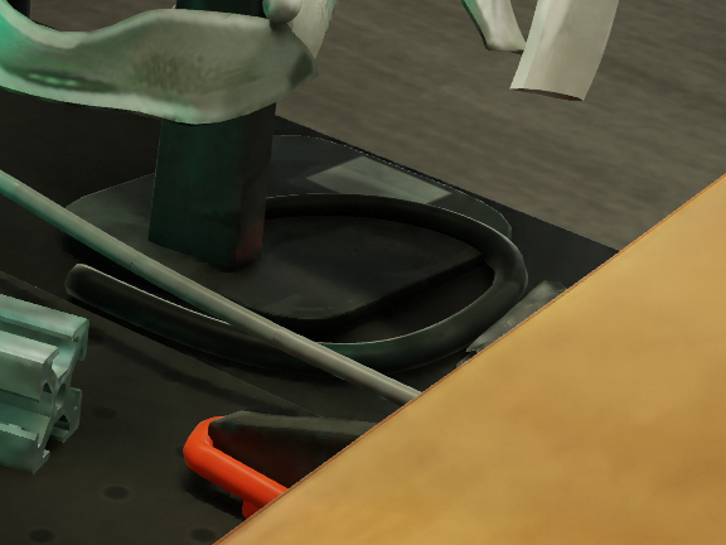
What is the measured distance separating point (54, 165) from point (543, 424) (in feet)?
1.235

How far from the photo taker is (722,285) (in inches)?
21.48

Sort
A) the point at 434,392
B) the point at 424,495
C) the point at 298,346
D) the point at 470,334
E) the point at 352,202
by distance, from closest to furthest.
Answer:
the point at 424,495, the point at 434,392, the point at 298,346, the point at 470,334, the point at 352,202

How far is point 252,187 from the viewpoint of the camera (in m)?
0.777

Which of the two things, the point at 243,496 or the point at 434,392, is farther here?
the point at 243,496

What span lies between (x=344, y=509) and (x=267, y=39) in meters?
0.231

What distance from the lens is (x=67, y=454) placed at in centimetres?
67.9

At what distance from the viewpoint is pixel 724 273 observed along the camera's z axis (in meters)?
0.550

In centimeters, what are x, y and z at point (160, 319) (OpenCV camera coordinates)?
(-5.2, 1.2, 75.5)

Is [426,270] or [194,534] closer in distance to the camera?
[194,534]

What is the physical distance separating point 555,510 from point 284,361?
280 mm

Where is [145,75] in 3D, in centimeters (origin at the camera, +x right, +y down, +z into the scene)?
(-4.9, -4.4, 66.0)

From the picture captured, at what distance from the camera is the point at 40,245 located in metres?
0.800

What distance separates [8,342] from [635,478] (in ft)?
0.743

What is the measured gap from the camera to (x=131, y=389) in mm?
709

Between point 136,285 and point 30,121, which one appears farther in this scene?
point 30,121

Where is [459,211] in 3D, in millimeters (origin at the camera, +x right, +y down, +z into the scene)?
(27, -17, 836)

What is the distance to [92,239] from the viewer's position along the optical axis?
0.721 m

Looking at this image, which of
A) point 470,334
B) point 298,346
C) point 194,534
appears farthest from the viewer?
point 470,334

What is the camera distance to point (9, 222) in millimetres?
810

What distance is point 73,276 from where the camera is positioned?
0.770m

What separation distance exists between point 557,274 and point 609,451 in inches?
12.91

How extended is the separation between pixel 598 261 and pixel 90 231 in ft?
0.547
